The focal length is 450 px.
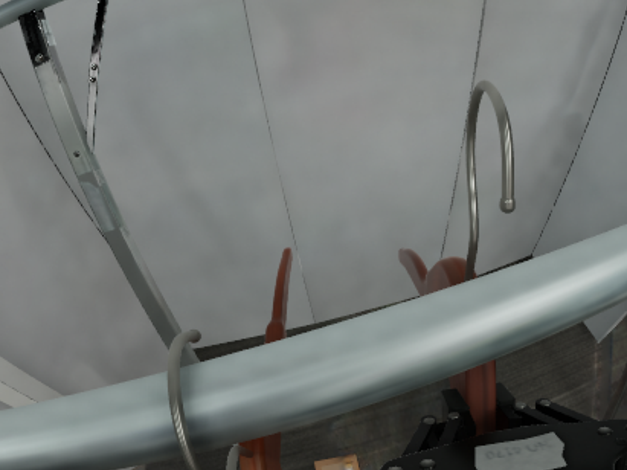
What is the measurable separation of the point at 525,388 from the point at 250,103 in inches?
45.05

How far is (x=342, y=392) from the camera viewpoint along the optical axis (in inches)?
4.48

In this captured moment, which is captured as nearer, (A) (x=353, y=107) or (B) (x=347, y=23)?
(B) (x=347, y=23)

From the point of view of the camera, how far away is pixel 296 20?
2.287 ft

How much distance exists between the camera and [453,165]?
39.72 inches

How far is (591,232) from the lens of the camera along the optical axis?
3.825ft

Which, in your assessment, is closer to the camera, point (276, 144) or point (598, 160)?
point (276, 144)

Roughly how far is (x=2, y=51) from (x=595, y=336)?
1.757 metres

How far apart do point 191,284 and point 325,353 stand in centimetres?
112.8

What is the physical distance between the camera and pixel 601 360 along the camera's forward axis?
1.241 m

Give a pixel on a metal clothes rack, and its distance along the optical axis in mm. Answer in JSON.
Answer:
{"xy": [485, 312], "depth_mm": 118}

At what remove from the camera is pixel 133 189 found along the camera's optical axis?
89.7 cm

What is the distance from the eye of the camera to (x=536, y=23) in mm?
736

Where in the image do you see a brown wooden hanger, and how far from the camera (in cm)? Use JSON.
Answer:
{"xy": [455, 266], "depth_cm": 19.1}

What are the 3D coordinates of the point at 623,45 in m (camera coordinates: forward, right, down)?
(0.801, 0.701, -0.449)

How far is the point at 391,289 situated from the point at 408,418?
41.3 centimetres

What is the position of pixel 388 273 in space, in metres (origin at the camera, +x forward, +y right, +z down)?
(1.336, 0.224, 0.117)

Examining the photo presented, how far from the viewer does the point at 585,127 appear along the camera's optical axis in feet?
3.387
